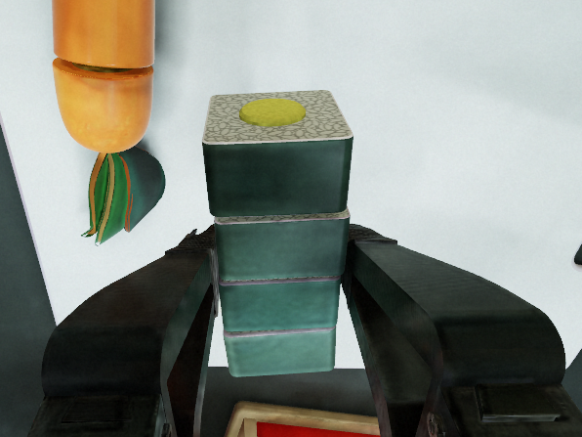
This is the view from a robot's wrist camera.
1. How far are the fingers' ends from the orange toy carrot at <104, 128>, in cm? Round it.
Approx. 8 cm
2. Point <346, 25> — how far ahead of the fingertips along the approach axis, in cm? Round it.
Approx. 8 cm
3. In which direction and by how much should the end effector translate sideways to align with point <346, 25>, in cm? Round it.
Right by 3 cm
